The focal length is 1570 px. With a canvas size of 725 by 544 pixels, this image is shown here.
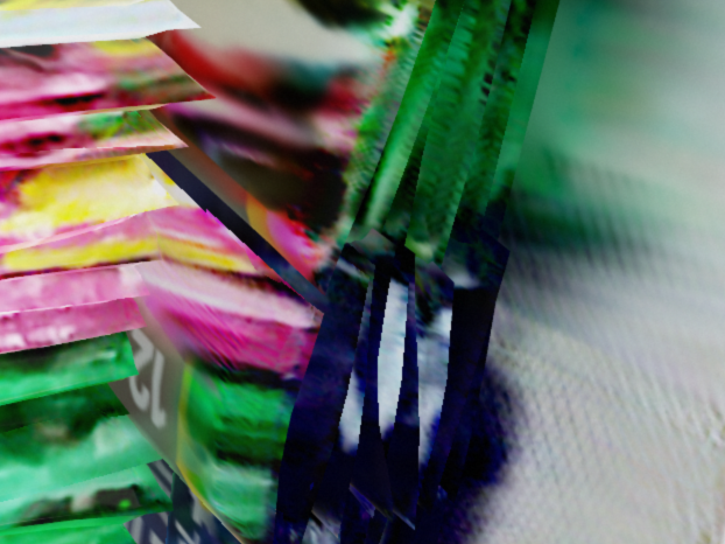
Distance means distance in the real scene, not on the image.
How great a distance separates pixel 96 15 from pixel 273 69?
0.042 meters

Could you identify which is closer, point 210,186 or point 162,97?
point 162,97

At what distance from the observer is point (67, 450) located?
1.302ft

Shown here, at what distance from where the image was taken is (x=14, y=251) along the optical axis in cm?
36.1

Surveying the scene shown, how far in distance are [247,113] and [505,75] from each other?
0.199 ft

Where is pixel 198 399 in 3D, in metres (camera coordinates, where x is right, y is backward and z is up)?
(-0.039, -0.379, -0.031)

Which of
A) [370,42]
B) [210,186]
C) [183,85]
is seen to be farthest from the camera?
[210,186]

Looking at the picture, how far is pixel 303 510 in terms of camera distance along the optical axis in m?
0.391

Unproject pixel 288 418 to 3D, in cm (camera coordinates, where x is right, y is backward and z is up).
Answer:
(-1.7, -36.4, -3.4)

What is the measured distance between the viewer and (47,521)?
0.395 m

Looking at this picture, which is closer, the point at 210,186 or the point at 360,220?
the point at 360,220

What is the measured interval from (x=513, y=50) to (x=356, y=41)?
0.040m

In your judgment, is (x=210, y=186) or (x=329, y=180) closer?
(x=329, y=180)

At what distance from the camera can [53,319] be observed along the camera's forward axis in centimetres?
38.0

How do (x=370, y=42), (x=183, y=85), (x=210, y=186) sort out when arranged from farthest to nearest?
1. (x=210, y=186)
2. (x=183, y=85)
3. (x=370, y=42)

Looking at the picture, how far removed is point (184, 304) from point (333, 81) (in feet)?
0.231

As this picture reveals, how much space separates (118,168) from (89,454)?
0.250 feet

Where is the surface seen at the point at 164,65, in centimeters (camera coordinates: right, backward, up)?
(-4.6, -36.2, 4.7)

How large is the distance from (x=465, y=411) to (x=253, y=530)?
65 millimetres

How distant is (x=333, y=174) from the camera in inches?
13.69

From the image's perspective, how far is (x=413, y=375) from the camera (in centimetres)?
38.6

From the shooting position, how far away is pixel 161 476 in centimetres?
43.4

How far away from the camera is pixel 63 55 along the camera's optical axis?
349mm
